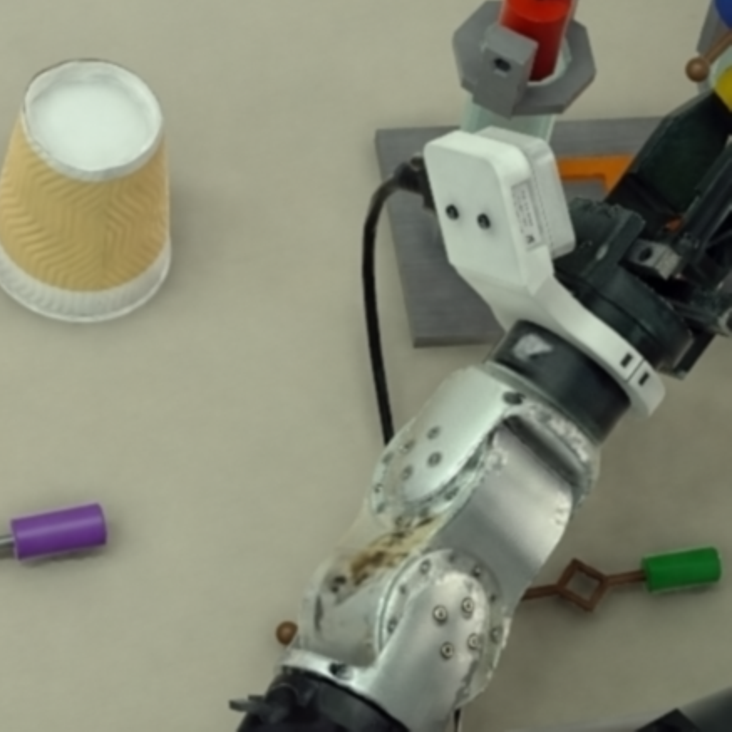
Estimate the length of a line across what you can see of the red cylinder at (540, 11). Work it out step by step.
True size ≈ 2.4 cm
Endpoints: (502, 2), (567, 18)
Size in the image = √((567 − 502)² + (18 − 2)²) = 67 px
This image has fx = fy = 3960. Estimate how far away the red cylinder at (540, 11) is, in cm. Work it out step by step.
Distance from the camera = focal length × true size ÷ size in the image = 3960 × 2.4 ÷ 67 = 141.9 cm
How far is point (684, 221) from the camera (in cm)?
136.1
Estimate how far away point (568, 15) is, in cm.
143.1
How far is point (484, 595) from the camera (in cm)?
133.5
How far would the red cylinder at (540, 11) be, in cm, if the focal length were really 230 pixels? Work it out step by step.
Distance from the camera = focal length × true size ÷ size in the image = 230 × 2.4 ÷ 67 = 8.2 cm
